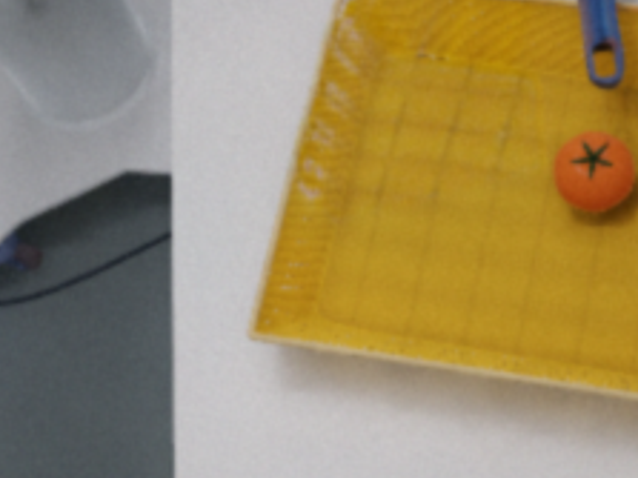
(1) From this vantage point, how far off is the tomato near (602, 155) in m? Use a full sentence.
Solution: The camera sees the tomato near (602, 155) at a depth of 1.34 m.
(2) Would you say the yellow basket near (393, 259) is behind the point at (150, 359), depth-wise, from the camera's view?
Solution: no
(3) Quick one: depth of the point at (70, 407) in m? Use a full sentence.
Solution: The point at (70, 407) appears at a camera distance of 2.21 m.
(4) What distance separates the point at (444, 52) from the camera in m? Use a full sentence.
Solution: The point at (444, 52) is at a depth of 1.45 m.
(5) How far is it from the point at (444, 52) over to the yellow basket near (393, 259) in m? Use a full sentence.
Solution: The 3D distance between the point at (444, 52) and the yellow basket near (393, 259) comes to 0.19 m.
